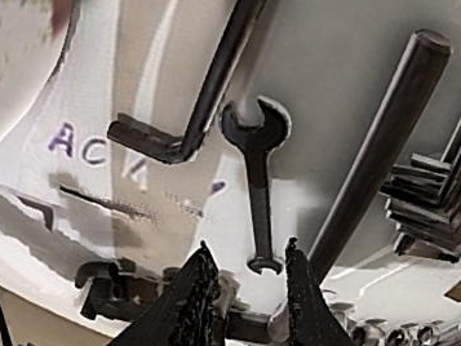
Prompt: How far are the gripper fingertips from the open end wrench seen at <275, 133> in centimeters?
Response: 4 cm

